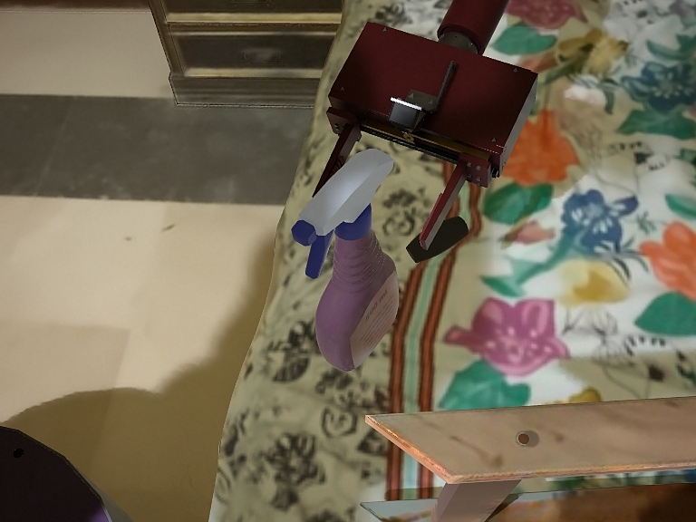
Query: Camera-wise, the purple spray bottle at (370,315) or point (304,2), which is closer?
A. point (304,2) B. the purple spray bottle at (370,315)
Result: B.
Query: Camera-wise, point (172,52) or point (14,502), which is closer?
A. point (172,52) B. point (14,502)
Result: B.
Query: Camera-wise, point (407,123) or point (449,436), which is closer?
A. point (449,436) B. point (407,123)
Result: A.
